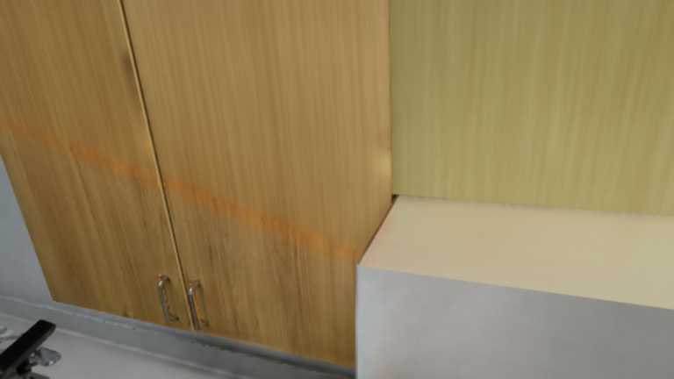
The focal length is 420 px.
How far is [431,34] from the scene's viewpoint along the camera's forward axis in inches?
21.87

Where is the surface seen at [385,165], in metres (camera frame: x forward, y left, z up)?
(0.642, -0.074, 0.037)

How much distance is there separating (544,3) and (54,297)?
123.6cm

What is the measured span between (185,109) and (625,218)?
68.2 cm

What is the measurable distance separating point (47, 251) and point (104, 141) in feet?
1.308

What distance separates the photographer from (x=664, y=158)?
51.5 centimetres

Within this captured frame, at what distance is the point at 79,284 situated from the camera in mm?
1027

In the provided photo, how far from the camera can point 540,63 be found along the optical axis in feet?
1.720

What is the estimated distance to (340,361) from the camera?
2.693ft

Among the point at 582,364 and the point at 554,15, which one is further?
the point at 554,15

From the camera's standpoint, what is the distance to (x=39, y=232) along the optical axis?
3.303ft

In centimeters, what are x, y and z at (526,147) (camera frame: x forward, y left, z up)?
(56.5, -25.2, 5.6)

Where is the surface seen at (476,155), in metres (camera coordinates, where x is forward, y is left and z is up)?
(0.591, -0.196, 0.047)

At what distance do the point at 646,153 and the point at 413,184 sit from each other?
0.292m

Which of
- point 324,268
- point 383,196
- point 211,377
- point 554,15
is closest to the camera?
point 554,15

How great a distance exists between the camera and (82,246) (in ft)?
3.177

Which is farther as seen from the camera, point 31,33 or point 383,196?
point 31,33

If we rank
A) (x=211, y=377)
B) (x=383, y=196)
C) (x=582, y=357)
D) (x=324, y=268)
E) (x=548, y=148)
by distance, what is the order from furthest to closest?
(x=211, y=377)
(x=324, y=268)
(x=383, y=196)
(x=548, y=148)
(x=582, y=357)

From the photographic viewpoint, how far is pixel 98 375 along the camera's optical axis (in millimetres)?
1509

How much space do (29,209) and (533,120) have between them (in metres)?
1.075

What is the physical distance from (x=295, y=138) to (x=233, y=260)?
0.295m

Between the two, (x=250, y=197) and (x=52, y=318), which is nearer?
(x=250, y=197)

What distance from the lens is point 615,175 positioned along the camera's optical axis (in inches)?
21.27
